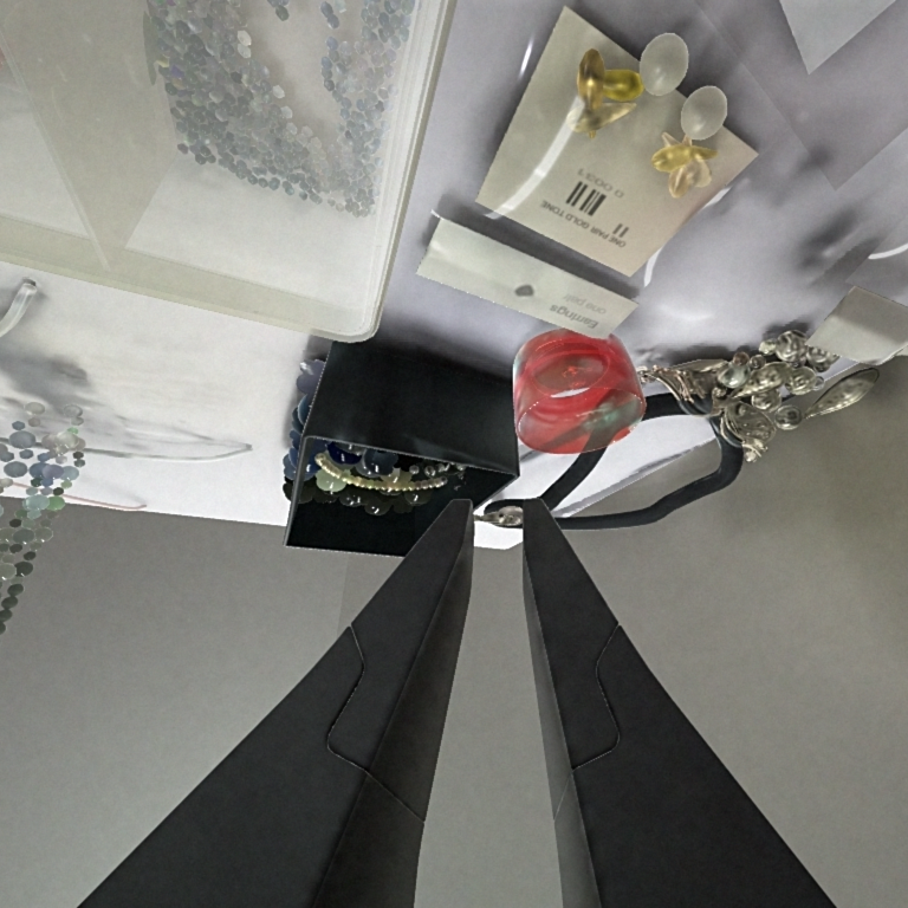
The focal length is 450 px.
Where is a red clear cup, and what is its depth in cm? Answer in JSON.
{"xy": [552, 350], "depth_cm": 14.2}
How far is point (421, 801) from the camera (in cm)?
6.7
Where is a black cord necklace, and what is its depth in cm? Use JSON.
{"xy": [739, 422], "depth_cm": 18.4}
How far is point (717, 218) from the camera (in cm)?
11.2
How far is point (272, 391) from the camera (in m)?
0.18
